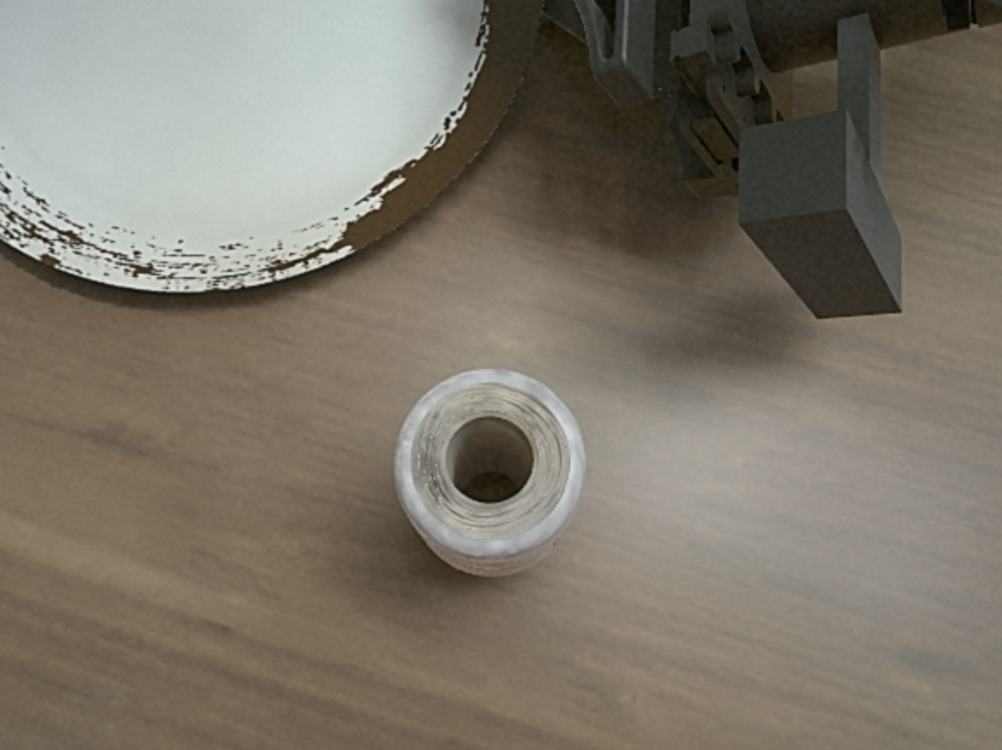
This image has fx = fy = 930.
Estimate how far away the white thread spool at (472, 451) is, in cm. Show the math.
Physical size ≈ 4.9 cm
Edge pixels: (421, 400), (559, 538)
Size in the image = √((559 - 421)² + (538 - 400)²) = 195 px
Distance from the camera = focal length · physical size / size in the image = 930 · 4.9 / 195 = 23.4 cm
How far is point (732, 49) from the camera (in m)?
0.256
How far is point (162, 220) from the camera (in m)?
0.357
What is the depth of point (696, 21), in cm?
25.5
